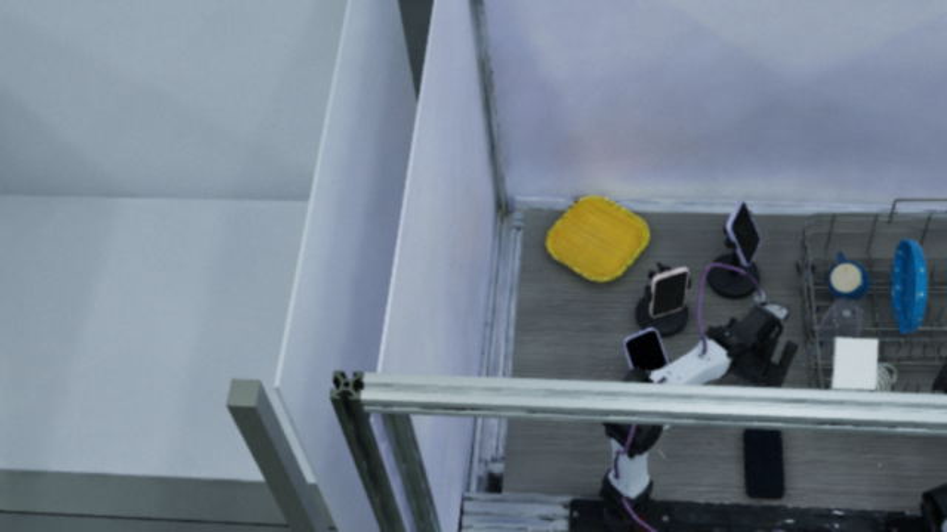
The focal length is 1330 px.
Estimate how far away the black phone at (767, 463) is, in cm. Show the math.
Physical size ≈ 7.8 cm
Edge pixels: (744, 464), (784, 463)
Size in the image = √((784 − 744)² + (464 − 463)²) = 40 px
Distance = focal length × physical size ÷ size in the image = 1330 × 7.8 ÷ 40 = 259.4 cm
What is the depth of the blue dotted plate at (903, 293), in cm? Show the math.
Physical size ≈ 18.9 cm
Edge pixels: (909, 239), (909, 333)
Size in the image = 333 − 239 = 94 px
Distance = focal length × physical size ÷ size in the image = 1330 × 18.9 ÷ 94 = 267.4 cm
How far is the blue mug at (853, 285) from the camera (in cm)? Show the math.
Physical size ≈ 8.8 cm
Edge pixels: (830, 269), (866, 294)
Size in the image = √((866 − 830)² + (294 − 269)²) = 44 px
Distance = focal length × physical size ÷ size in the image = 1330 × 8.8 ÷ 44 = 266.0 cm
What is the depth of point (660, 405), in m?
1.65
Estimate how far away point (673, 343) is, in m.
2.83
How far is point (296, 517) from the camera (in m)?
2.06
